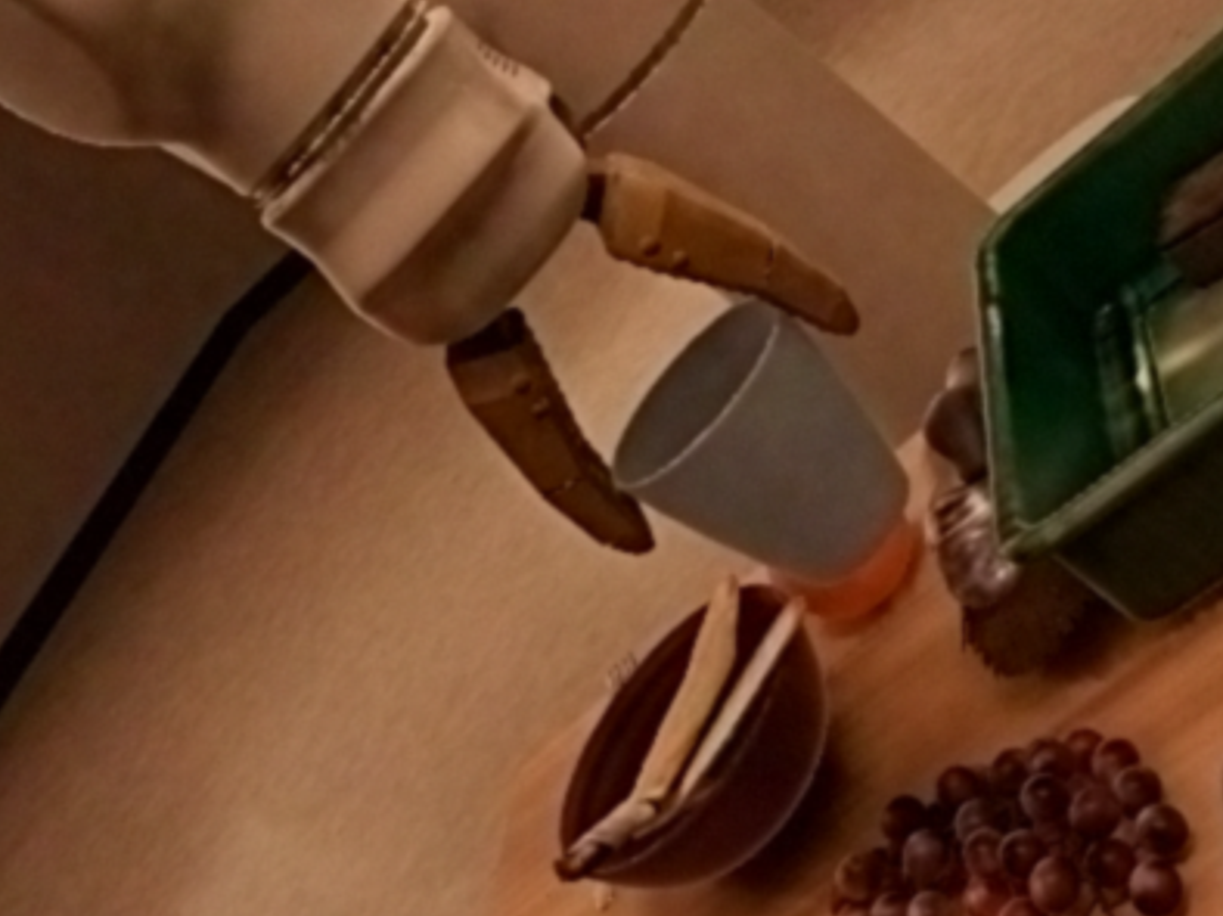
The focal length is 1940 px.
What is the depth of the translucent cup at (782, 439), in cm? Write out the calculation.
Real span ≈ 7.1 cm
Endpoints: (720, 544), (830, 360)
Apparent span = √((830 − 720)² + (544 − 360)²) = 214 px
Distance = focal length × real span ÷ apparent span = 1940 × 7.1 ÷ 214 = 64.4 cm
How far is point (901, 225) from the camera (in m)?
1.251
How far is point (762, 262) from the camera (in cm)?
61.8
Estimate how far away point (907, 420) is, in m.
1.304
